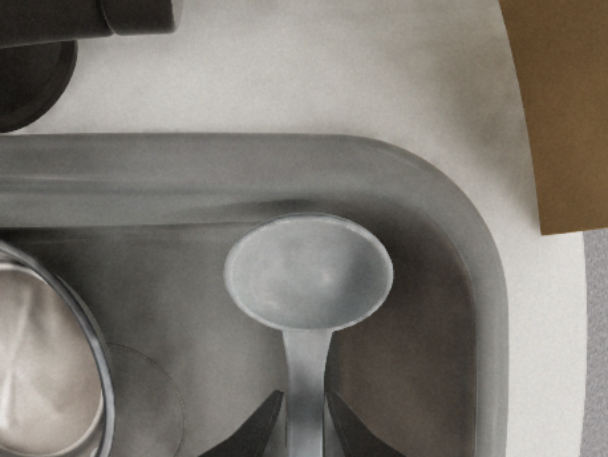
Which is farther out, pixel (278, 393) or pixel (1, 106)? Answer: pixel (278, 393)
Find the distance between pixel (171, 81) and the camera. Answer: 9.3 cm
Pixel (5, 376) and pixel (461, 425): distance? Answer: 16.0 cm
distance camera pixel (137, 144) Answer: 8.5 cm
